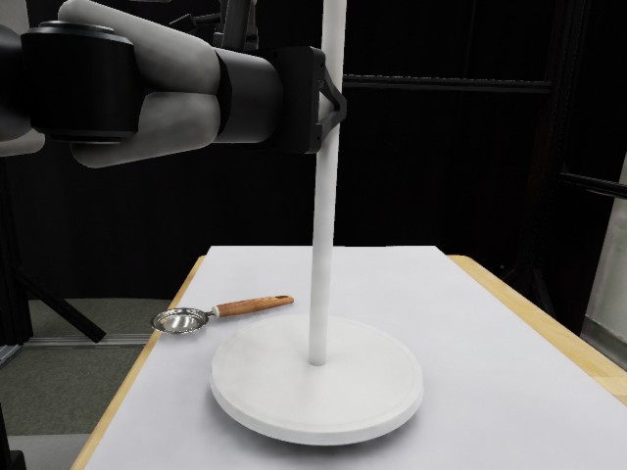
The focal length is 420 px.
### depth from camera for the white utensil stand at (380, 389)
~39 centimetres

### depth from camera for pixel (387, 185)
~204 centimetres

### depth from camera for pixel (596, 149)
~165 centimetres

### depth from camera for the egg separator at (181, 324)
~56 centimetres

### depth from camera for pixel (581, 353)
~56 centimetres

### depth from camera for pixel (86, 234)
~199 centimetres

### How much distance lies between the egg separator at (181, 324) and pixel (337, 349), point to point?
~23 centimetres

